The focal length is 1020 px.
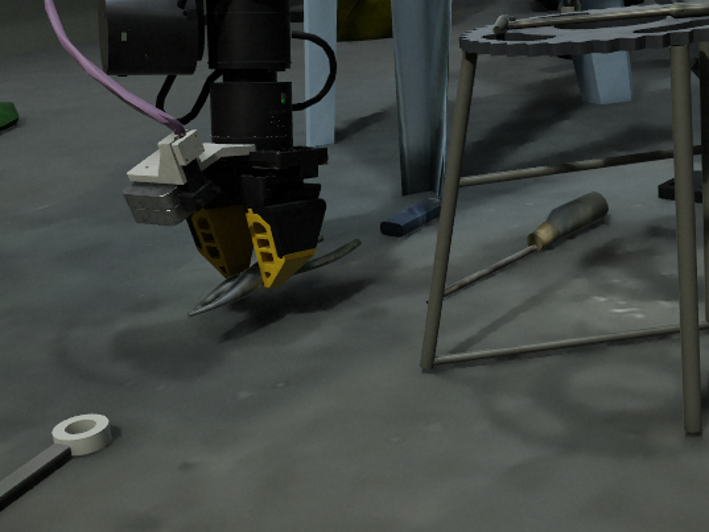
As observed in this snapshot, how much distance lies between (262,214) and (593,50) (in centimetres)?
27.6

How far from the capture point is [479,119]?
140.7cm

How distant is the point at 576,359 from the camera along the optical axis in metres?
0.623

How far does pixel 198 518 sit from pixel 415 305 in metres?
0.291

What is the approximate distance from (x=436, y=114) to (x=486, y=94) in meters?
0.606

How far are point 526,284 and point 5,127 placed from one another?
130.0 centimetres

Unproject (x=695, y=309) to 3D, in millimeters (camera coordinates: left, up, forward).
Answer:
(-167, -21, 501)

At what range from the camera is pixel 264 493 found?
51.0 cm

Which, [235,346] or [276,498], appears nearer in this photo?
[276,498]

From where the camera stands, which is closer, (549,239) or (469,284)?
(469,284)

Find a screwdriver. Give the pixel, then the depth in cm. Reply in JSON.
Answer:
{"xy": [586, 215], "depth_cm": 86.0}

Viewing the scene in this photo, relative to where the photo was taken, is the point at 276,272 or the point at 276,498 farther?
the point at 276,272

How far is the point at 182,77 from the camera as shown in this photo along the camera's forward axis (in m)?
2.274

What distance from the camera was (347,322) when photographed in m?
0.723

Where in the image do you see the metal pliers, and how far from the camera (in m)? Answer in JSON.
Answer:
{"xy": [227, 288], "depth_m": 0.708}

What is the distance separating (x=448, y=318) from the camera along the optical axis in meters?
0.710

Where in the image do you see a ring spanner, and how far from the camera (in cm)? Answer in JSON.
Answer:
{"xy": [81, 433], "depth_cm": 57.2}

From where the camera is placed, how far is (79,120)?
1807 millimetres

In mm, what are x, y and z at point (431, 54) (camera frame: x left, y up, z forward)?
(-77, 212, 1021)

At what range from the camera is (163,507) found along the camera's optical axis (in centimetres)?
50.7
